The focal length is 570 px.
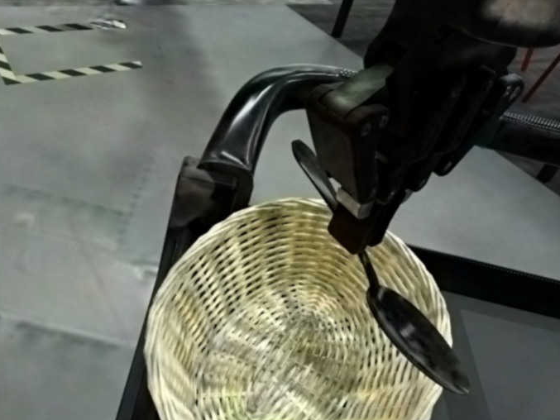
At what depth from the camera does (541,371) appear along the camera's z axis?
448 mm

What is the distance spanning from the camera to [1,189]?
1.62 m

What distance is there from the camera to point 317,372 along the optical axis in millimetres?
376

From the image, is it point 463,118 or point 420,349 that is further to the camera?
point 420,349

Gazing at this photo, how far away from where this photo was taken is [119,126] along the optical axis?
205.6cm

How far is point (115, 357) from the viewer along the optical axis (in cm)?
129.7

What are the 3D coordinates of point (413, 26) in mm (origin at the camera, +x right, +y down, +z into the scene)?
(48, -68, 221)

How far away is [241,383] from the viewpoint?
1.166 ft

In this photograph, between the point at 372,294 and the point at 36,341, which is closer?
the point at 372,294

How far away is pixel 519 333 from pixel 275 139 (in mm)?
1852

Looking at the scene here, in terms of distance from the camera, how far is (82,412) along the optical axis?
1169mm

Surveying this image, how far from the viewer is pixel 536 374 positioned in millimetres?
444

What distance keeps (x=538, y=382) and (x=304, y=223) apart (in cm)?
19.5

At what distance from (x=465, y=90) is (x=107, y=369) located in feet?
3.89

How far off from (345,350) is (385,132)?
18.6 centimetres

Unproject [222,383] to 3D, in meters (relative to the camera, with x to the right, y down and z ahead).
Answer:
(-0.036, 0.106, 0.349)
